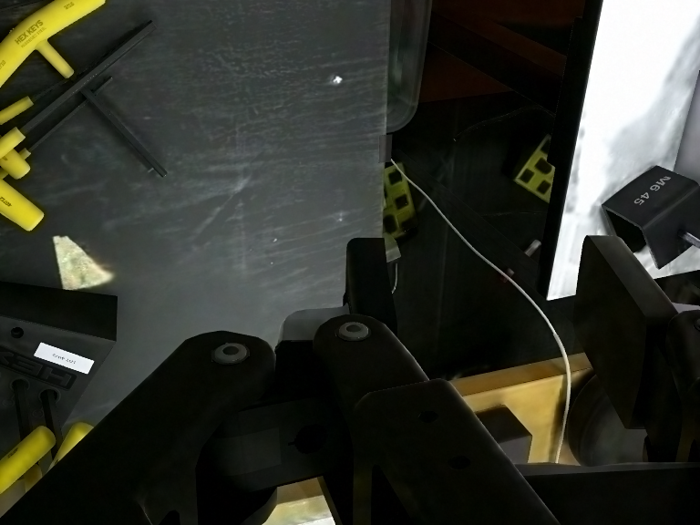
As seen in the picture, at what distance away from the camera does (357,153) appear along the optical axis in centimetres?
69.8

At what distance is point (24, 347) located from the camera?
618 mm

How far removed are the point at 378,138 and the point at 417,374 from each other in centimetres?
59.8

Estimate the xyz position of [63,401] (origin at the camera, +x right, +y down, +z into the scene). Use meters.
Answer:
(-0.219, 0.106, 0.645)

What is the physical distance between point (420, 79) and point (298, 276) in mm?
579

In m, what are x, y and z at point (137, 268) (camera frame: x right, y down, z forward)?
(-0.168, 0.005, 0.667)

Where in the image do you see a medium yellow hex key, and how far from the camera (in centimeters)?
(55, 15), 53.9 centimeters

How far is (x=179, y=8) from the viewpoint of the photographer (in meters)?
0.584

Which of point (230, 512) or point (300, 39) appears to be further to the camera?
point (300, 39)

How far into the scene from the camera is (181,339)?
2.348 ft

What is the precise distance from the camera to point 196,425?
0.103 metres

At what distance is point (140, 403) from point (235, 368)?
0.048ft

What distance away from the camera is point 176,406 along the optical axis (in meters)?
0.105

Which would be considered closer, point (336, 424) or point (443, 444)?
point (443, 444)

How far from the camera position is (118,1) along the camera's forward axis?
566 mm

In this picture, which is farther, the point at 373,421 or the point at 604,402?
the point at 604,402

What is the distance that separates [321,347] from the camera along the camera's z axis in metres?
0.122

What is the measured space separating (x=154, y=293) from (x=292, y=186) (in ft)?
0.465
